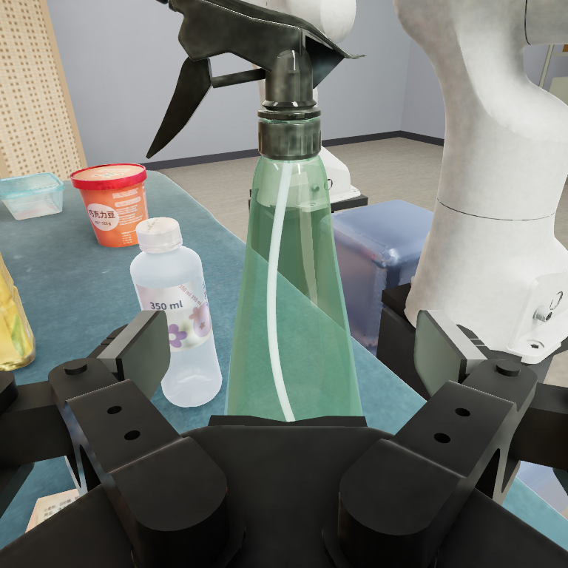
Query: From the camera's point of view, is the clear plastic food box at (28, 211) or the green spray bottle at (287, 298) farther away?
Result: clear plastic food box
Query: From the camera's point of view, is the spot at (343, 30) or the spot at (460, 117) farther away?
Result: spot at (343, 30)
Query: From the camera's point of view, is the spot at (511, 450) or the spot at (455, 226) farther away?
Result: spot at (455, 226)
Query: From the camera's point of view, is the spot at (49, 230) or the spot at (530, 183) farther away?
Result: spot at (49, 230)
Query: distance from the clear plastic food box at (28, 211) to the spot at (460, 117)? Measure in centimetres. Digits only.
Result: 80.7
Query: Camera distance of the spot at (414, 254)? Measure in centimetres. Digits only.
Result: 62.2
